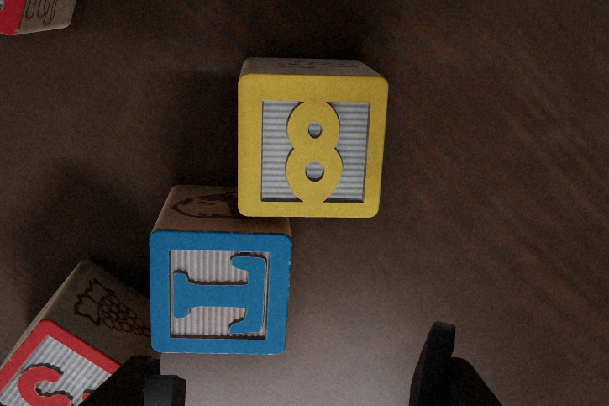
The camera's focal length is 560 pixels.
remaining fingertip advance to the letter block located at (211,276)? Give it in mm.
30
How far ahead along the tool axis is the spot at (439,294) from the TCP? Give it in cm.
6.0
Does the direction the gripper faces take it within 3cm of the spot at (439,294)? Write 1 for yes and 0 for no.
0
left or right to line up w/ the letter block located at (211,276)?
left
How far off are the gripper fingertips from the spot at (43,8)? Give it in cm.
8.7
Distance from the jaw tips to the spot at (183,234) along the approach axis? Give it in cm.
2.9
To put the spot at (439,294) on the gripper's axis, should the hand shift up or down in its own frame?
down
